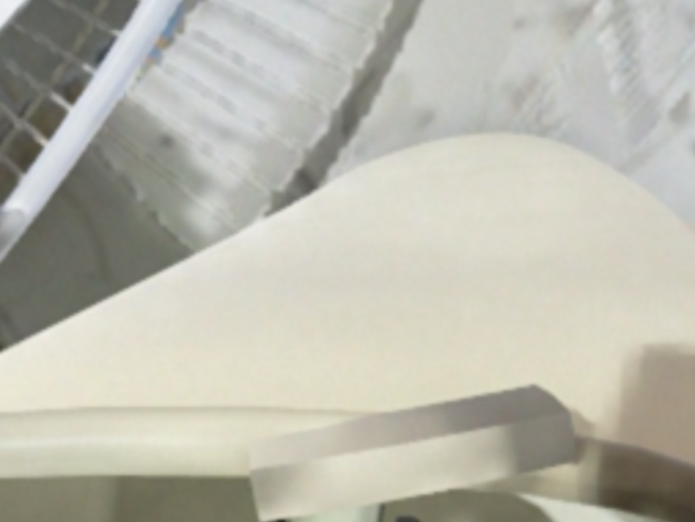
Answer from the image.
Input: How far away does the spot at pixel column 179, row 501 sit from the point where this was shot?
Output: About 20.1cm.
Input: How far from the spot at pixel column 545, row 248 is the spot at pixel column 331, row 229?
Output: About 3.5cm.
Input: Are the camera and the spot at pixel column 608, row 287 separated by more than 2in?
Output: Yep.
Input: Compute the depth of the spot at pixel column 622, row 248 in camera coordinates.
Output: About 7.9cm.
